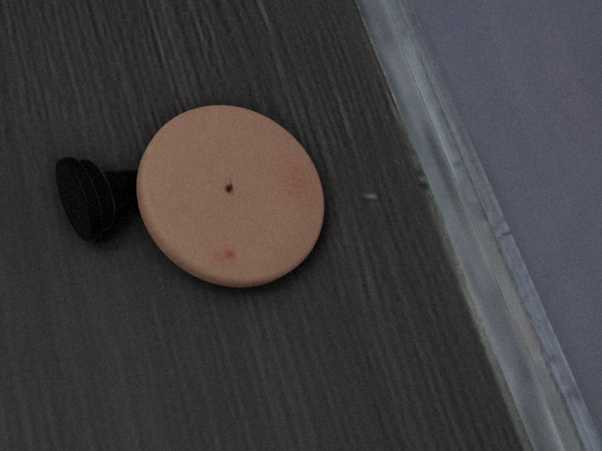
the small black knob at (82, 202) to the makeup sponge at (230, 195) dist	4.0 cm.
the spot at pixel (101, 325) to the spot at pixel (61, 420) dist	2.6 cm.
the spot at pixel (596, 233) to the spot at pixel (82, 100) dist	17.2 cm.
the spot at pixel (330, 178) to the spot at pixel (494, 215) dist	8.0 cm.
